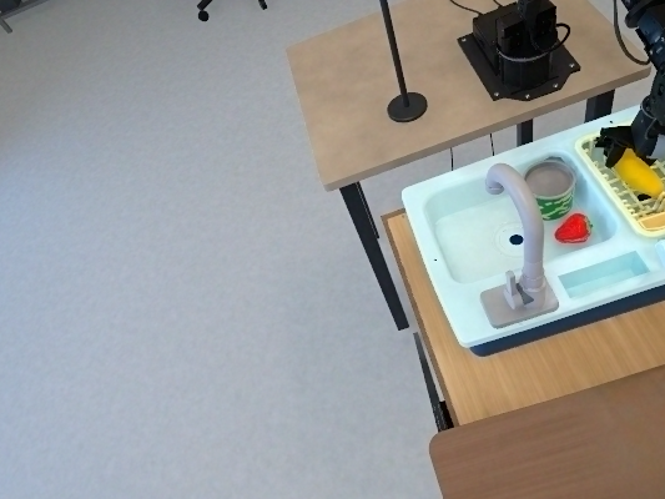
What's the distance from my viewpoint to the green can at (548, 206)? 0.716 m.
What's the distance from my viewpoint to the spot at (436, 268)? 0.684 m.
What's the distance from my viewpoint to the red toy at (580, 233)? 0.680 m.
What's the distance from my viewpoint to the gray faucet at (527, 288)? 0.581 m.
